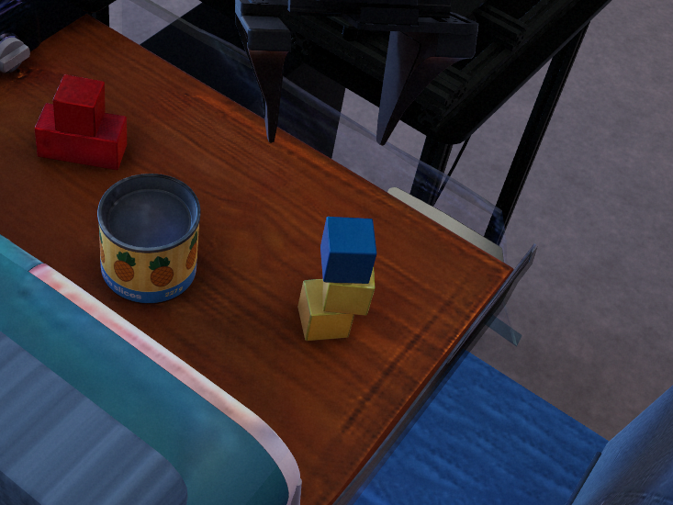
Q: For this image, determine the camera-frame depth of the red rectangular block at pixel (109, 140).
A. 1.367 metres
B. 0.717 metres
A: B
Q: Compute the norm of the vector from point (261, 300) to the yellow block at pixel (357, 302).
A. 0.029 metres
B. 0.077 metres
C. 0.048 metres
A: B
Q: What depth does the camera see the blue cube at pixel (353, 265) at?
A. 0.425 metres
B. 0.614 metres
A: B
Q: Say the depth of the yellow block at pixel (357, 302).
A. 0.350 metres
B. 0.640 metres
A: B
